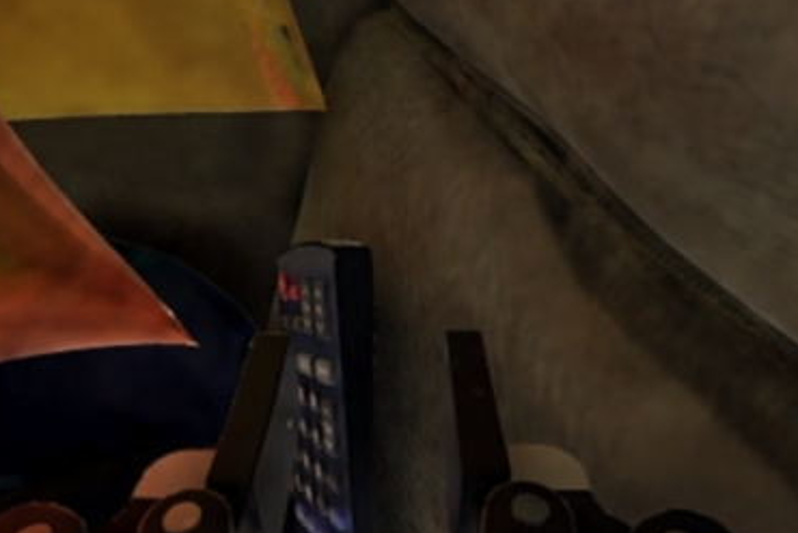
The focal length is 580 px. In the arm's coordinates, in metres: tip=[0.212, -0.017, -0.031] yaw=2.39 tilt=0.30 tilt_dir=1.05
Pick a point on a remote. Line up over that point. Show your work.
Remote: pixel (341, 270)
Spot straight below the gripper: (365, 308)
Gap right in the image ≈ -0.005 m
Gap up in the image ≈ 0.008 m
Image right, in the arm's axes = (cos(yaw), sin(yaw)) = (cos(2.39), sin(2.39)) = (-0.731, 0.683)
Image up, in the arm's axes = (-sin(yaw), cos(yaw)) = (-0.683, -0.731)
Move = gap right · image right + gap up · image up = -0.005 · (-0.731, 0.683) + 0.008 · (-0.683, -0.731) = (-0.002, -0.009) m
Target = tip + move = (0.212, -0.017) + (-0.002, -0.009) = (0.210, -0.026) m
Length of the move = √((-0.002)² + (-0.009)²) = 0.009 m
Lined up to begin with (within 0.02 m)? 0.009 < 0.02, so yes
